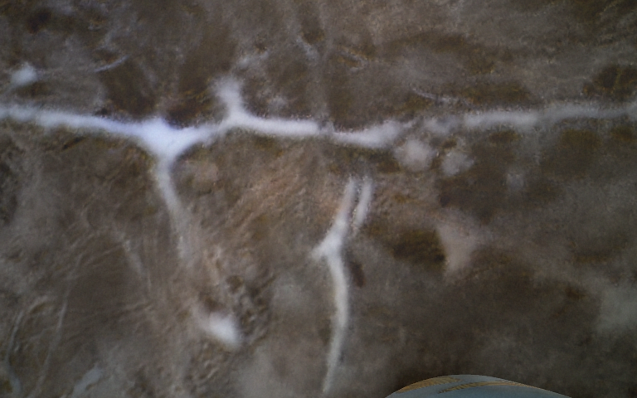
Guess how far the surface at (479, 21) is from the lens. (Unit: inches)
8.5 in.

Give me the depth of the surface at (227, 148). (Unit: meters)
0.211 m.

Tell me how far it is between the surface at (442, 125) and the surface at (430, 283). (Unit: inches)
2.1 in.

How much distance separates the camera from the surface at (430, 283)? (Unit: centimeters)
19.9 cm.

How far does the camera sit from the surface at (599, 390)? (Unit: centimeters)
19.0 cm.

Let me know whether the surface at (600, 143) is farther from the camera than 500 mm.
Nope.

